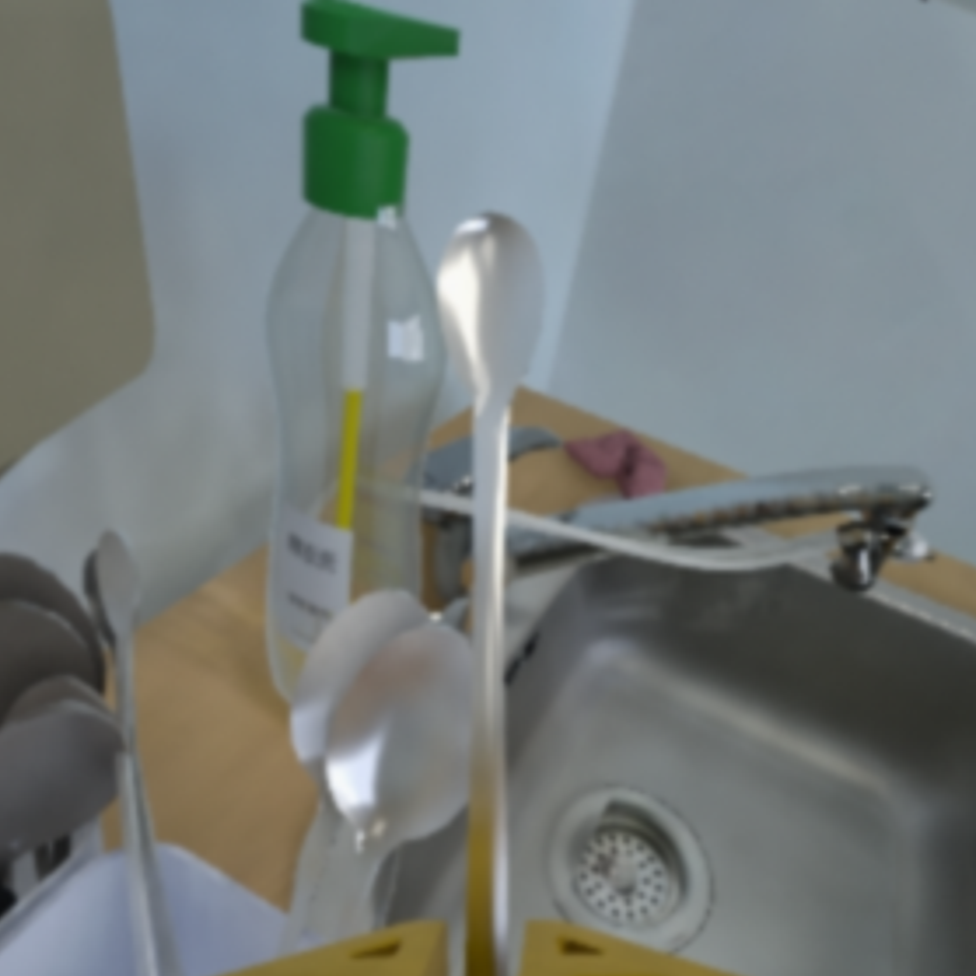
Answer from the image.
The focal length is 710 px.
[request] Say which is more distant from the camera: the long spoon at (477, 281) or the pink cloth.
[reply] pink cloth
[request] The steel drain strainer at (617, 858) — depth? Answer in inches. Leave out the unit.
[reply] 19.7
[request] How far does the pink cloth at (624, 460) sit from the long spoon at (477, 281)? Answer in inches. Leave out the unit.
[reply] 19.4
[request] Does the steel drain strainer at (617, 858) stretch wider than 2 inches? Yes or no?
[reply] Yes
